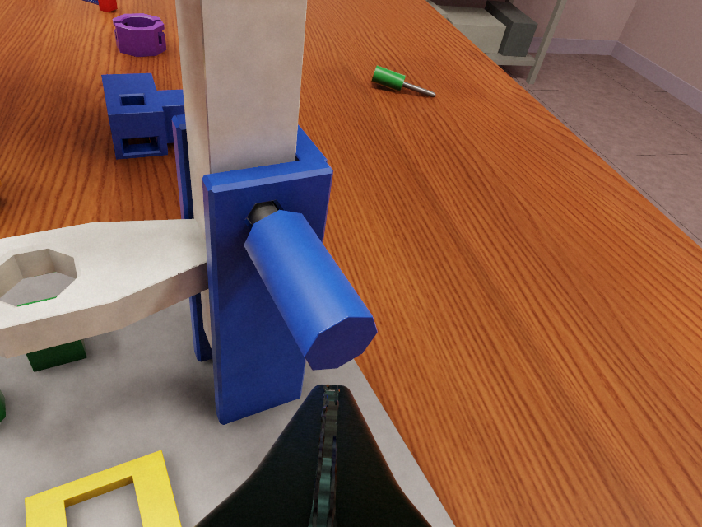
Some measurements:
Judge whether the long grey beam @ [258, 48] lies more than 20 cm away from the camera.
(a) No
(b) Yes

(a) No

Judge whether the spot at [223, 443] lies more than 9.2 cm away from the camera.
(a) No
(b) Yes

(b) Yes

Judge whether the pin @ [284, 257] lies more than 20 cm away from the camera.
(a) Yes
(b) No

(b) No

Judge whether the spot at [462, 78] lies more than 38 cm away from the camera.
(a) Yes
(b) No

(a) Yes

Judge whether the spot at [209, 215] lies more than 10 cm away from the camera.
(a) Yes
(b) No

(a) Yes

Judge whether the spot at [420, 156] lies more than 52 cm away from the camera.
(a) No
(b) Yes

(a) No

